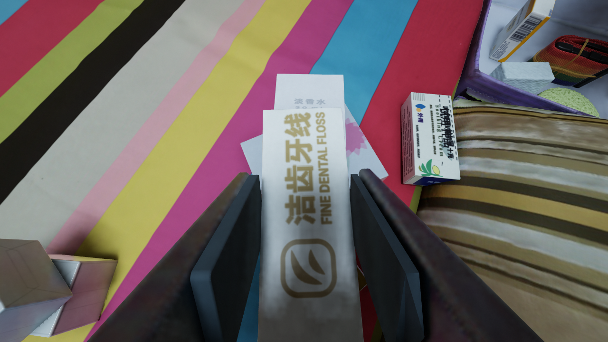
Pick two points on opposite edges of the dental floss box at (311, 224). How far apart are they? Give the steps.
Real size ≈ 2.9 cm
Endpoints: (261, 224), (352, 224)
Apparent size = 352 − 261 = 91 px
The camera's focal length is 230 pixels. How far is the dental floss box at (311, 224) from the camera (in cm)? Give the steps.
Depth = focal length × real size ÷ apparent size = 230 × 2.9 ÷ 91 = 7.3 cm
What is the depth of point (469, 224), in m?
0.150
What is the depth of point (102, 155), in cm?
20.1
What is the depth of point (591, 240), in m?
0.122
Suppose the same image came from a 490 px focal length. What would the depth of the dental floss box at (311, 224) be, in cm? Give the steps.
Depth = focal length × real size ÷ apparent size = 490 × 2.9 ÷ 91 = 15.6 cm
